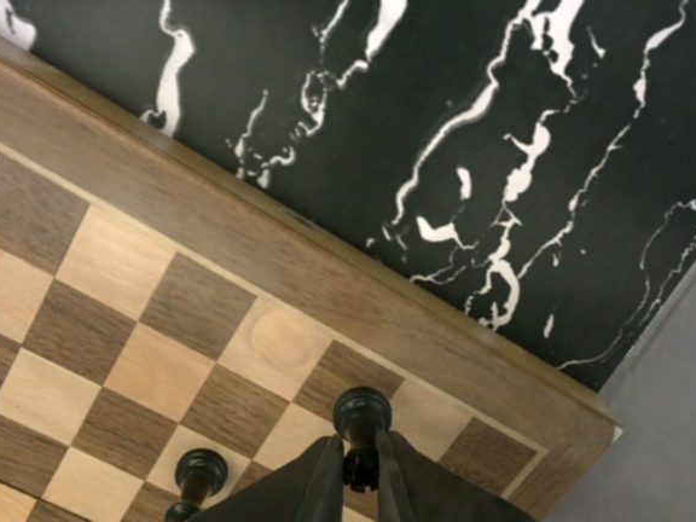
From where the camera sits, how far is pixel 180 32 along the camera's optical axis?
0.183m

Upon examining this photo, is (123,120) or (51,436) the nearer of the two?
(123,120)

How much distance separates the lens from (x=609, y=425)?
0.202 metres

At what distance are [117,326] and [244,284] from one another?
47 mm

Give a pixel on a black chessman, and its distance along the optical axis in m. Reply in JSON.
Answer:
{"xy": [365, 415], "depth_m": 0.154}

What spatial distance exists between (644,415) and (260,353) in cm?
17.1

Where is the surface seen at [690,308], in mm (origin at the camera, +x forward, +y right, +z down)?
(240, 153, 21)

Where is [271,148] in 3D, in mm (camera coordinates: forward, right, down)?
(195, -27, -40)

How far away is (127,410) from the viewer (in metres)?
0.200

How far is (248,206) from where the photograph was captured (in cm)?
17.7

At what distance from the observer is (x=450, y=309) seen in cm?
20.6

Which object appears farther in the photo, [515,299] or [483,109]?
[515,299]

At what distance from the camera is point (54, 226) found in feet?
0.585

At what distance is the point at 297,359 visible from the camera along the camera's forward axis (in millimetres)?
193

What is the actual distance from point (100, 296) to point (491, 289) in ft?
0.463

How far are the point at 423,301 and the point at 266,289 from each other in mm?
56

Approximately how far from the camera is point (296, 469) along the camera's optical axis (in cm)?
11.7

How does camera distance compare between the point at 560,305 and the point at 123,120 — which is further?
the point at 560,305
